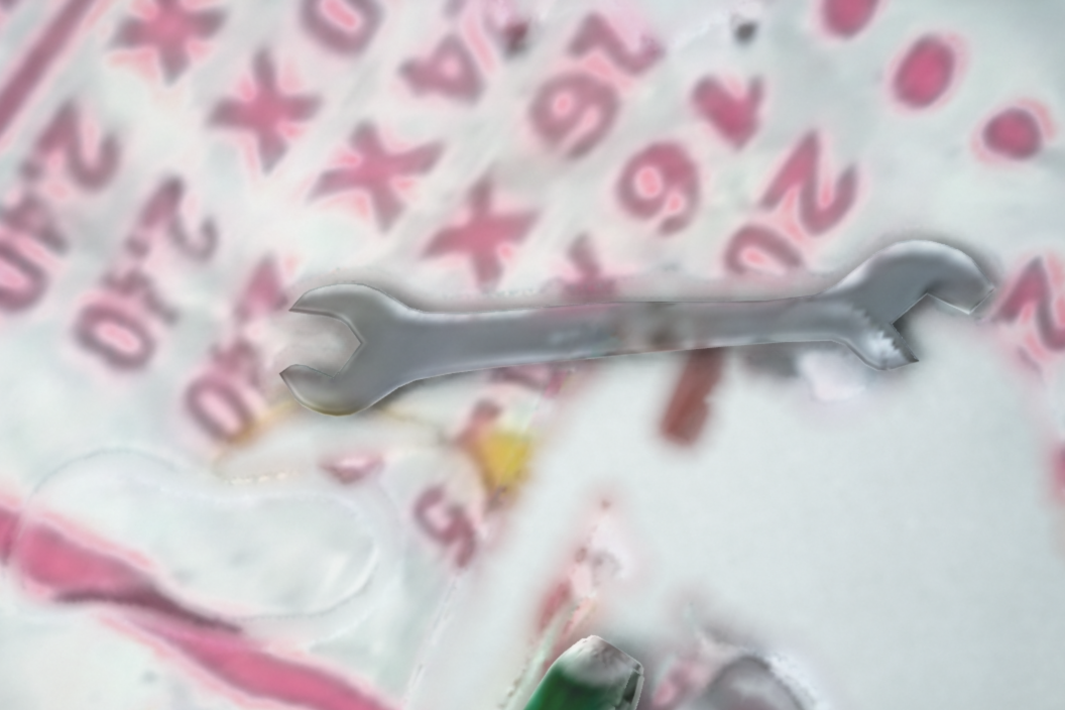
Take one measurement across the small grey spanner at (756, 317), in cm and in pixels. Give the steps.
Physical size ~ 11.2 cm
Endpoints: (357, 348), (982, 301)
Size in pixels = sqrt((982 - 357)**2 + (348 - 301)**2) = 627 px
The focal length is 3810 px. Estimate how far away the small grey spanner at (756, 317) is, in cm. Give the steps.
Depth = focal length * physical size / size in pixels = 3810 * 11.2 / 627 = 68.1 cm
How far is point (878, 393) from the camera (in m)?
0.683
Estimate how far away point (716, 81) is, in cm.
69.3
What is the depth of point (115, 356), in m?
0.689
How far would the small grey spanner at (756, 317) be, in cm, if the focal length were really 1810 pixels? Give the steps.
Depth = focal length * physical size / size in pixels = 1810 * 11.2 / 627 = 32.3 cm
